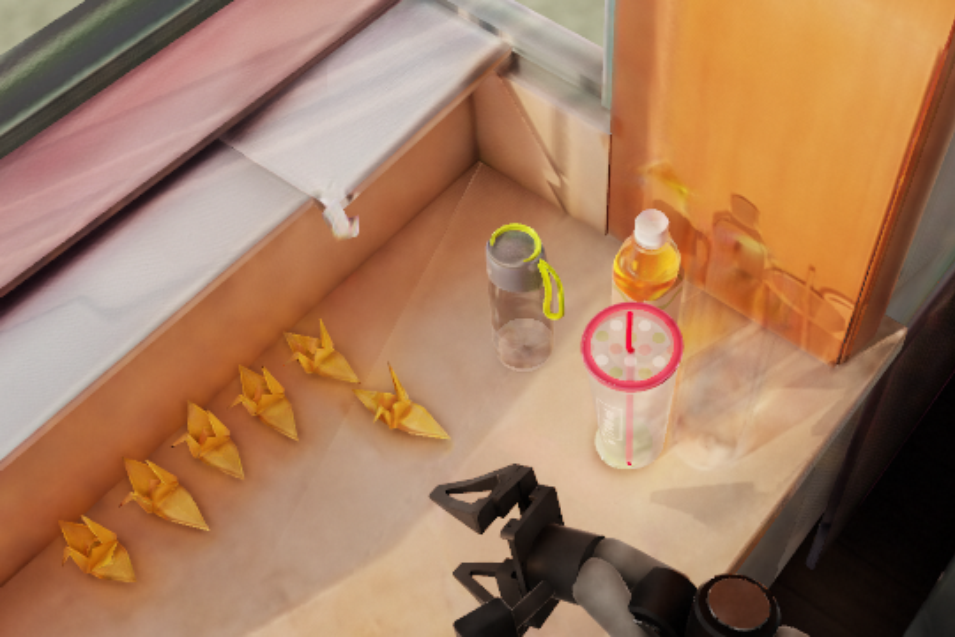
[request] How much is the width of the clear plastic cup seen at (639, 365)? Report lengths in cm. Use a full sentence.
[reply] Measured across, the clear plastic cup seen at (639, 365) comes to 7.7 cm.
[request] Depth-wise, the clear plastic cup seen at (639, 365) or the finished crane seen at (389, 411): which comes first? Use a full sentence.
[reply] Between the clear plastic cup seen at (639, 365) and the finished crane seen at (389, 411), the one more in the foreground is the clear plastic cup.
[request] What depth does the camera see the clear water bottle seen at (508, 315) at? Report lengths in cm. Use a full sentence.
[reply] As far as I can tell, the clear water bottle seen at (508, 315) is 113.4 cm from the camera.
